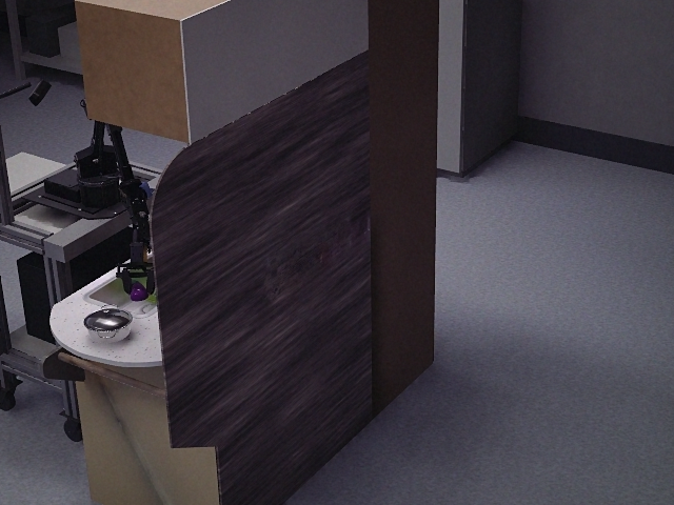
Operator: Between point (479, 354) and the silver metal pot at (118, 335), what's closest to the camera?
Robot: The silver metal pot at (118, 335) is closer to the camera.
Operator: Between point (314, 102) and point (581, 453), what's closest to the camera?
Robot: Point (314, 102) is closer to the camera.
Operator: Between point (242, 284) and point (418, 267), what's closest to the camera?
Robot: Point (242, 284) is closer to the camera.
Operator: Between point (556, 291) and point (483, 420), what's closest to the camera?
Robot: Point (483, 420) is closer to the camera.
Operator: How far is point (418, 267) located from the silver metal pot at (118, 335)?
Robot: approx 0.98 m
